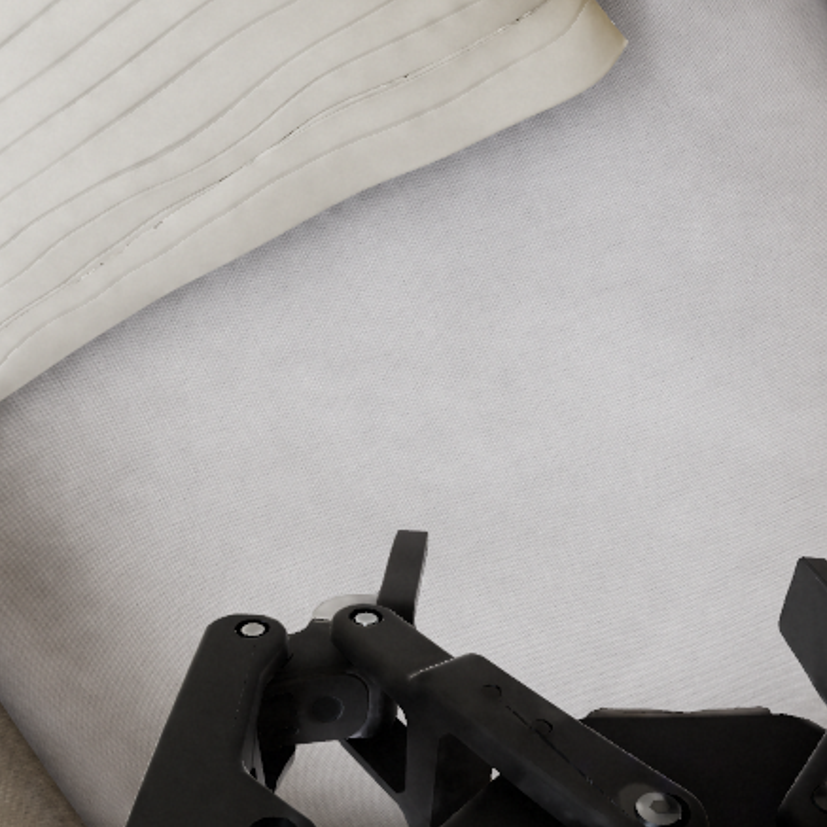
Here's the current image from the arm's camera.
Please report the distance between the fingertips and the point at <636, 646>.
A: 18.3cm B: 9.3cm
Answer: A
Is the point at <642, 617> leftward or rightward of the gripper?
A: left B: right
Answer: B
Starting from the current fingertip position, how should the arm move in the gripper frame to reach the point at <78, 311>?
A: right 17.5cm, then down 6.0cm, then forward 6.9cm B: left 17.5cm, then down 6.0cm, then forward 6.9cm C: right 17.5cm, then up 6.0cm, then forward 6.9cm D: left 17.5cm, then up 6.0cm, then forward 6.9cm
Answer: D
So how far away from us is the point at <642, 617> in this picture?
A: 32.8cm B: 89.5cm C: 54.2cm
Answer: A
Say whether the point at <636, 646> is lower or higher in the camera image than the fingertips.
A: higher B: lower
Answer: B
